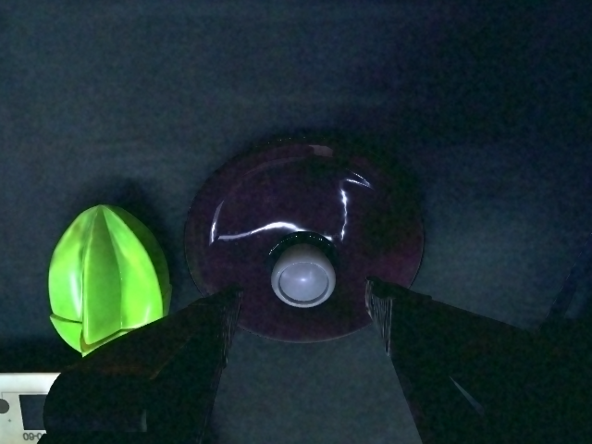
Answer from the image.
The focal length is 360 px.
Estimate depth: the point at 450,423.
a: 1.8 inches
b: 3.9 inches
b
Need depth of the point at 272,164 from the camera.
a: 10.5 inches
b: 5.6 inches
b
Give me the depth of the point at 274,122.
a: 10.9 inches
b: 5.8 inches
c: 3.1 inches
b
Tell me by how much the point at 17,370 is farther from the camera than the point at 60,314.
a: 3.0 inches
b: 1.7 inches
b
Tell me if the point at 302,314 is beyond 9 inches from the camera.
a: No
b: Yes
a
